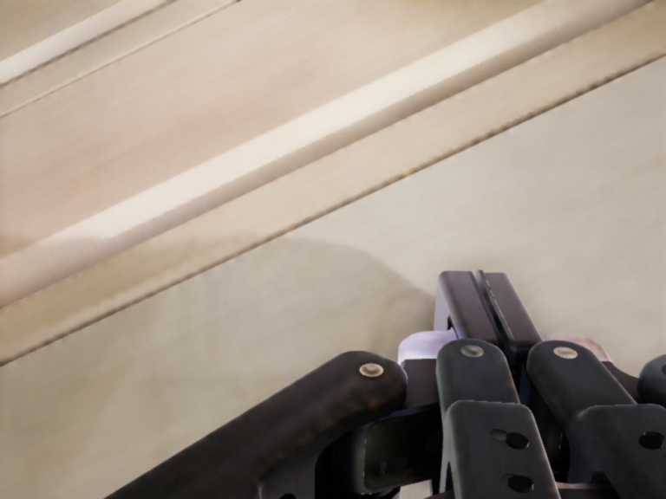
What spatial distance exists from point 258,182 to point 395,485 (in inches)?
5.99

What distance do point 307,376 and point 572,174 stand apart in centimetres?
11.3

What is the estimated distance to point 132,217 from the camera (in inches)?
10.17

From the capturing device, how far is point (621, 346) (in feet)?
0.536

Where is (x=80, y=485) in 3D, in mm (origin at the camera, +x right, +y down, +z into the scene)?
(-66, 62, 189)

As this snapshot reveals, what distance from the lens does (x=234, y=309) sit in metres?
0.208

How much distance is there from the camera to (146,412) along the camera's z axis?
19.6 centimetres

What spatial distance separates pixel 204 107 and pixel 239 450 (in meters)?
0.198

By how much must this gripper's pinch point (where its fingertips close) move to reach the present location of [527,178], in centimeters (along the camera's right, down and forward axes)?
(2.2, -3.4, 3.0)

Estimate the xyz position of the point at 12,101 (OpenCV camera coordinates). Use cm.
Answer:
(-14.6, -6.7, 32.9)

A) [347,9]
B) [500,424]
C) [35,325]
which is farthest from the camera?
[347,9]

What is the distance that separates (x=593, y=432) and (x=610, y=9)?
192 mm

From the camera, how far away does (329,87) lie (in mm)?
258

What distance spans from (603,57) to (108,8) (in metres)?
0.240

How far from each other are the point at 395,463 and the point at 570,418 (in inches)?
1.18

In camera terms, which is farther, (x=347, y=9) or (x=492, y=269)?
(x=347, y=9)

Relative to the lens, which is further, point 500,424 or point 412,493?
point 412,493

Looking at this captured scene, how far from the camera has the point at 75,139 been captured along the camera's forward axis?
292mm

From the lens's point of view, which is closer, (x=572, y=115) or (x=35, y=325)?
(x=572, y=115)

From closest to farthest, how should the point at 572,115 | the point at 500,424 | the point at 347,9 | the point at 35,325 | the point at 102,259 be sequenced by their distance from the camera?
the point at 500,424, the point at 572,115, the point at 35,325, the point at 102,259, the point at 347,9

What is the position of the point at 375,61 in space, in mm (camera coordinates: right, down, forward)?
(15, -67, 258)

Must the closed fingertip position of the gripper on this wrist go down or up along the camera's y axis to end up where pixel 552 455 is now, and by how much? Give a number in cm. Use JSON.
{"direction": "down", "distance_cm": 2.2}

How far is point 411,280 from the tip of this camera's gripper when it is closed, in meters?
0.026

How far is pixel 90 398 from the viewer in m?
0.206

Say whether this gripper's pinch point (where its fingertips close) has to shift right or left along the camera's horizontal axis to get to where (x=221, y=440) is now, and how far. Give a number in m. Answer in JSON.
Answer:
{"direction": "left", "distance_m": 0.048}

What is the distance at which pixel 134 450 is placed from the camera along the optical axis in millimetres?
190

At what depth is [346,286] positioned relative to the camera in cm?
19.9
